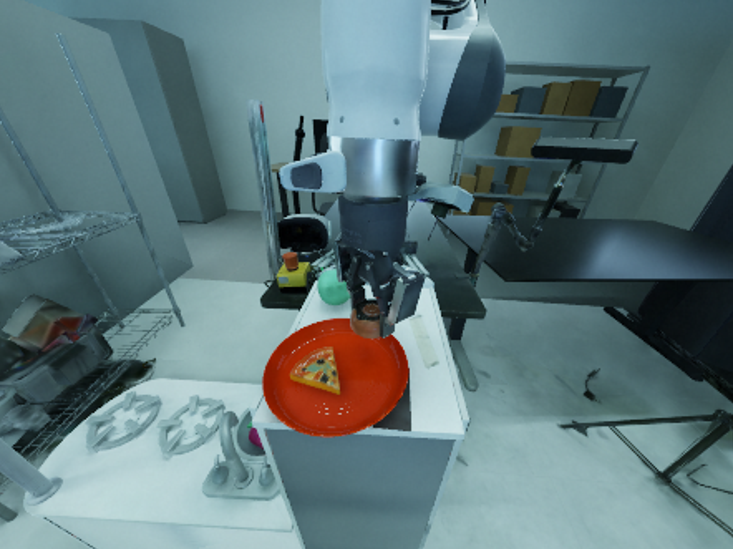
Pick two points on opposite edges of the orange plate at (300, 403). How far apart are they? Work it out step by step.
Actual size ≈ 17.6 cm
Opposite edges: (270, 355), (396, 403)
Apparent size = √((396 − 270)² + (403 − 355)²) = 135 px
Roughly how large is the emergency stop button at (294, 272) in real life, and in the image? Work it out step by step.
Actual size ≈ 11.4 cm
Opposite edges: (294, 252), (294, 293)
Apparent size = 293 − 252 = 41 px
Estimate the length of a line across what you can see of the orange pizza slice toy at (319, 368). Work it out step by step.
Actual size ≈ 5.4 cm
Opposite edges: (314, 386), (326, 346)
Apparent size = √((326 − 314)² + (386 − 346)²) = 42 px
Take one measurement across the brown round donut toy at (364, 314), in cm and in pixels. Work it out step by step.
Actual size ≈ 5.2 cm
Opposite edges: (364, 300), (364, 337)
Apparent size = 337 − 300 = 37 px
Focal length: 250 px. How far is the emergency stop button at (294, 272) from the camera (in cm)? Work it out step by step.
Distance = focal length × actual size ÷ apparent size = 250 × 11.4 ÷ 41 = 69.5 cm
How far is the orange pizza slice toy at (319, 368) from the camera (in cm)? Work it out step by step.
Distance = focal length × actual size ÷ apparent size = 250 × 5.4 ÷ 42 = 32.1 cm
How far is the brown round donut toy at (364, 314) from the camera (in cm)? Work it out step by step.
Distance = focal length × actual size ÷ apparent size = 250 × 5.2 ÷ 37 = 35.1 cm
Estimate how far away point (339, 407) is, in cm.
29.0
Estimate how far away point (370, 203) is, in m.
0.234
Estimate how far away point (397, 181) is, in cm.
21.9
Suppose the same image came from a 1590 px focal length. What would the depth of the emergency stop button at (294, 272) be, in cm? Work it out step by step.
Distance = focal length × actual size ÷ apparent size = 1590 × 11.4 ÷ 41 = 442.1 cm
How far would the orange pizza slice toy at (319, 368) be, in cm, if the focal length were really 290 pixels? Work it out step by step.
Distance = focal length × actual size ÷ apparent size = 290 × 5.4 ÷ 42 = 37.3 cm
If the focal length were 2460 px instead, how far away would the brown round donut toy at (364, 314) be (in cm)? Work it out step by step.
Distance = focal length × actual size ÷ apparent size = 2460 × 5.2 ÷ 37 = 345.7 cm
